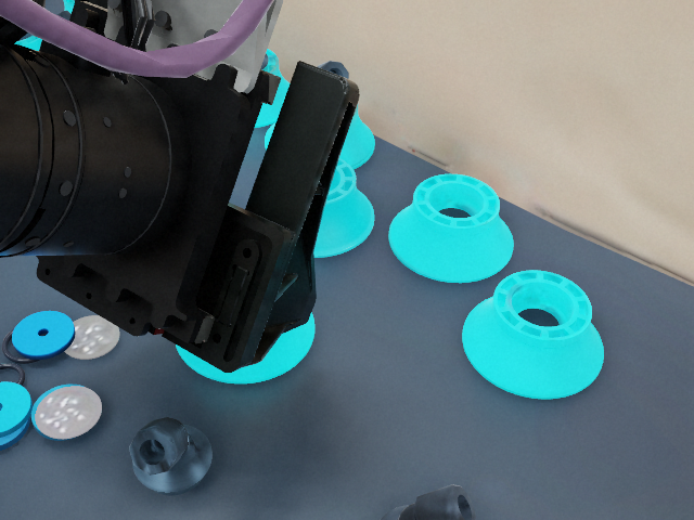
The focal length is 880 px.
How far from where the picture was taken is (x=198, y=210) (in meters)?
0.266

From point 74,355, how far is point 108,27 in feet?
0.511

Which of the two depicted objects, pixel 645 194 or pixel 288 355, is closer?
pixel 288 355

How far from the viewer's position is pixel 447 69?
1.544ft

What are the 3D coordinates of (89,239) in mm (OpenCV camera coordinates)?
(-72, -6, 247)

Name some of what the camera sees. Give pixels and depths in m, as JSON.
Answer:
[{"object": "dark grey angled fitting", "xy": [162, 449], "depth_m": 0.320}, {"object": "pale grey disc", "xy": [69, 417], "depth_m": 0.351}, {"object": "blue washer", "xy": [50, 347], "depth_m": 0.376}]

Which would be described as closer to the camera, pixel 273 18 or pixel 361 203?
pixel 273 18

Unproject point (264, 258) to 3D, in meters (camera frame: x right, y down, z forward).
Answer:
(-0.026, -0.001, 0.278)

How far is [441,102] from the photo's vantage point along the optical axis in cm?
48.4

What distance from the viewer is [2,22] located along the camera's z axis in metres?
0.225

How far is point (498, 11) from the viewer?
1.417 feet

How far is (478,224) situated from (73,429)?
201 mm

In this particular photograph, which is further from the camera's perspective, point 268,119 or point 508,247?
point 268,119

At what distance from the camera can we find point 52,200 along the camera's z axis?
22.2 centimetres

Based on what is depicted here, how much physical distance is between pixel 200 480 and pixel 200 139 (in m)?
0.140

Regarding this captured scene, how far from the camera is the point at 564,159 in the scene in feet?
1.478

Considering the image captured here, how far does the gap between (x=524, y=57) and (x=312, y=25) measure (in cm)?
14.2

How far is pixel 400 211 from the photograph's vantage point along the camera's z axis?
45.7 centimetres
